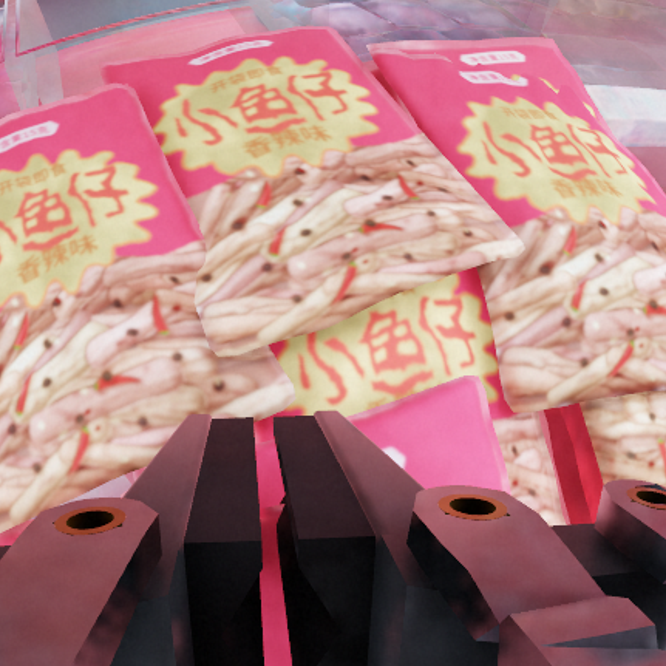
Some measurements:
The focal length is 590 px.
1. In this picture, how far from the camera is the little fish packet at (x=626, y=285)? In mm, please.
Roughly 142mm.
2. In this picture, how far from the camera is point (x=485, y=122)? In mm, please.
Roughly 170mm.
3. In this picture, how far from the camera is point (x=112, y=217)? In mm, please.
Roughly 135mm.
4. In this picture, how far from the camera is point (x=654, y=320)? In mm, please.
Roughly 138mm.
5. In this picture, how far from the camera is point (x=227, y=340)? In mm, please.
Roughly 121mm.
